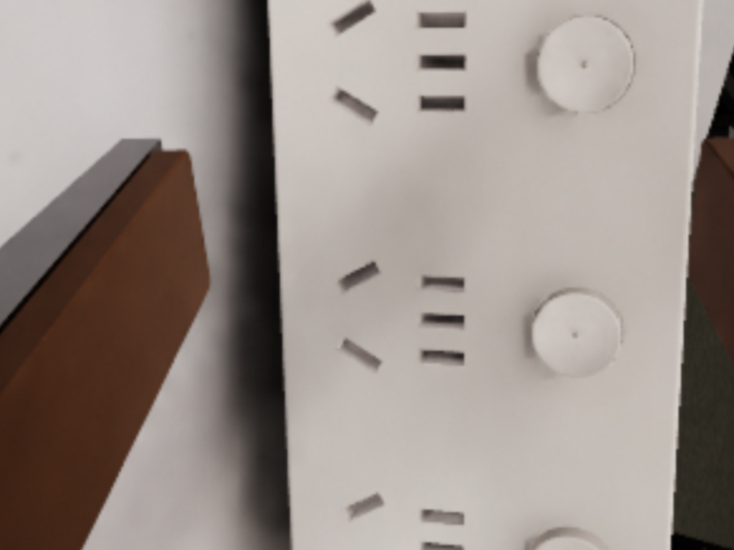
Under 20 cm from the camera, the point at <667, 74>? Yes
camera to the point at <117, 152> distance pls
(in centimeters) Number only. 8.2
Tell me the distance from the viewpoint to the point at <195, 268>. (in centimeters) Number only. 8.5
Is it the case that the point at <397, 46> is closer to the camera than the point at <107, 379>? No
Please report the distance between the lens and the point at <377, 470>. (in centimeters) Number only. 15.4
